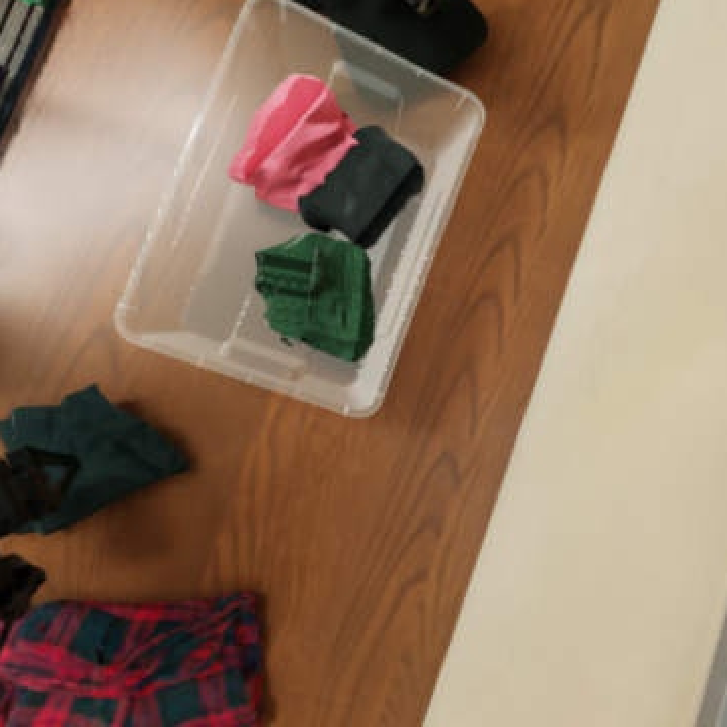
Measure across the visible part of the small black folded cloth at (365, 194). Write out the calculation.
True span ≈ 9.2 cm
Edges: (335, 168), (394, 218)
Span in pixels = √((394 − 335)² + (218 − 168)²) = 77 px
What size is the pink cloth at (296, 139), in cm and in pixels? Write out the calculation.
True span ≈ 14.3 cm
Edges: (255, 189), (333, 94)
Span in pixels = √((333 − 255)² + (189 − 94)²) = 123 px
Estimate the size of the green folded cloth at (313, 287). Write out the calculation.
True span ≈ 14.3 cm
Edges: (313, 231), (313, 348)
Span in pixels = 348 − 231 = 117 px
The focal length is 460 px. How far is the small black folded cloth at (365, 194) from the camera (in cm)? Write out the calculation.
Distance = focal length × true span ÷ span in pixels = 460 × 9.2 ÷ 77 = 55.0 cm
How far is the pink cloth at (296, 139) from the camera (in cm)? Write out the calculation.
Distance = focal length × true span ÷ span in pixels = 460 × 14.3 ÷ 123 = 53.5 cm
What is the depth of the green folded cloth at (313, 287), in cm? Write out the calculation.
Distance = focal length × true span ÷ span in pixels = 460 × 14.3 ÷ 117 = 56.2 cm
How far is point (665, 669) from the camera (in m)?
0.344
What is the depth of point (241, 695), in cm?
56.1
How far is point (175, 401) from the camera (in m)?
0.580
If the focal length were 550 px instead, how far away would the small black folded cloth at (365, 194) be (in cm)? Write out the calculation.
Distance = focal length × true span ÷ span in pixels = 550 × 9.2 ÷ 77 = 65.7 cm
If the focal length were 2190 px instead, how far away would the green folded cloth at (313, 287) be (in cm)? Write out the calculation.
Distance = focal length × true span ÷ span in pixels = 2190 × 14.3 ÷ 117 = 267.7 cm
